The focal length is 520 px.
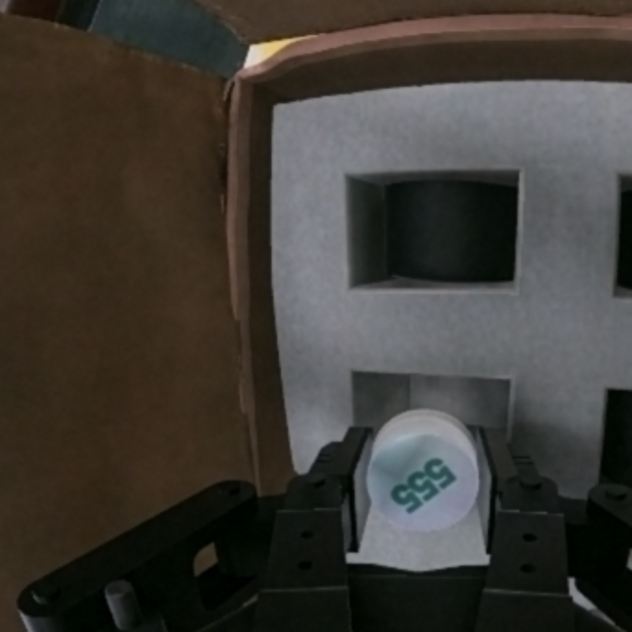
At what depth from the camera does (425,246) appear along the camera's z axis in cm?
16.5

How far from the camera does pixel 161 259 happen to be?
0.154m

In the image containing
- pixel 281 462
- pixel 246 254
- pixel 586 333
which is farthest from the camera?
pixel 281 462

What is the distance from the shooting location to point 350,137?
0.166 meters

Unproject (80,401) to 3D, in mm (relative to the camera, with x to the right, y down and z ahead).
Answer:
(-64, 21, 128)

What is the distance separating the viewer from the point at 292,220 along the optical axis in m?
0.180

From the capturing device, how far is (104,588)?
0.073 meters

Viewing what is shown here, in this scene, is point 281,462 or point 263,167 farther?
point 281,462

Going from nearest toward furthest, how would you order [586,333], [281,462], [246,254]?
[586,333], [246,254], [281,462]

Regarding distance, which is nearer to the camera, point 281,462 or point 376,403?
point 376,403

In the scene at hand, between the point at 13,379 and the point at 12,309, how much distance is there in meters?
0.016

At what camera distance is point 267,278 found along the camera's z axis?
201mm

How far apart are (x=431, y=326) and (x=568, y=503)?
0.248 feet

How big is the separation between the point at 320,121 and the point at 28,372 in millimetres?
120

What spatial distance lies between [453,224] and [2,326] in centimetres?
13.2

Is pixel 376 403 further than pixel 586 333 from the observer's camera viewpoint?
Yes

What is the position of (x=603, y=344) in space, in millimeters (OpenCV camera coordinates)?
(85, 7, 136)

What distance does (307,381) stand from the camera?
0.186 m

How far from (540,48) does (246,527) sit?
6.21 inches

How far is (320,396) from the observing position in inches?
7.25

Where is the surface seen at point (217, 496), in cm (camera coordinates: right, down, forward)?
(-2.3, 3.8, 10.6)

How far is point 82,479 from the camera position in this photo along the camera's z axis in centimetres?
12.6

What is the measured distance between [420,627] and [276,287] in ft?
0.454
